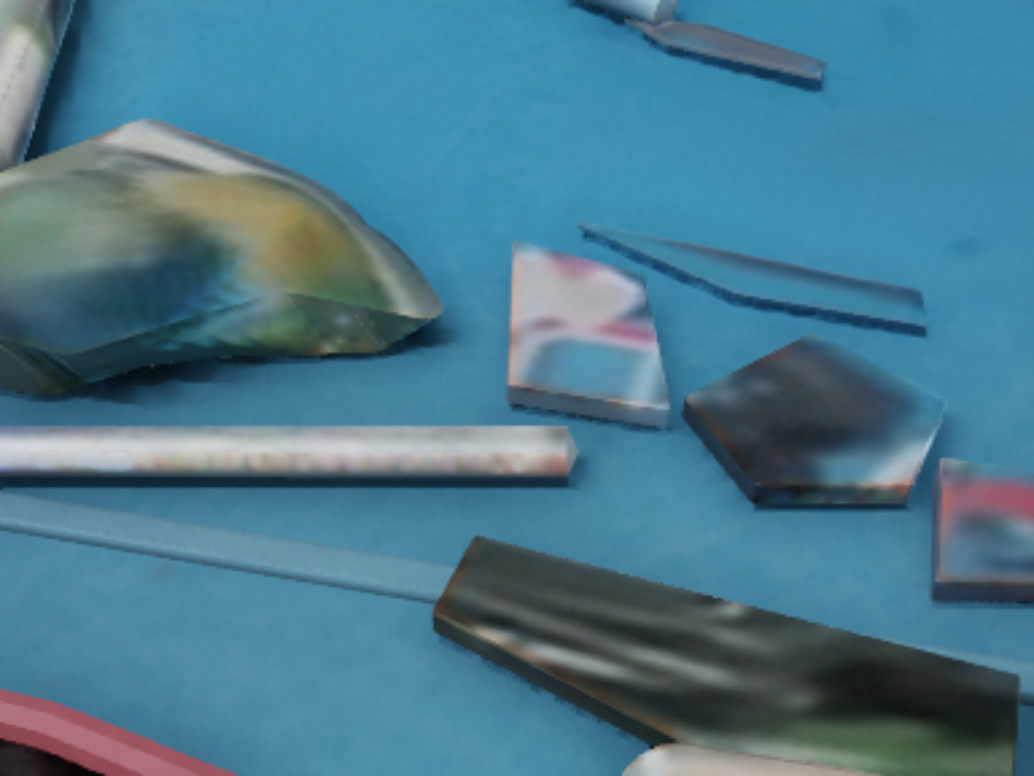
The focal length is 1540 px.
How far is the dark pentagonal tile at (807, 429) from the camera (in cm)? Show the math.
Physical span ≈ 2.3 cm
Edges: (713, 382), (915, 483)
Span in the image = √((915 - 713)² + (483 - 382)²) = 226 px
Distance from the camera = focal length × physical span / span in the image = 1540 × 2.3 / 226 = 15.7 cm
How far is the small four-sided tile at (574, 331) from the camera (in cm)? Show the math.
Physical span ≈ 1.6 cm
Edges: (509, 321), (656, 345)
Span in the image = √((656 - 509)² + (345 - 321)²) = 149 px
Distance from the camera = focal length × physical span / span in the image = 1540 × 1.6 / 149 = 16.5 cm
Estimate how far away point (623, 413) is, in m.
0.162
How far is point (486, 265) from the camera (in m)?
0.184
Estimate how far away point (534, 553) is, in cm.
14.7
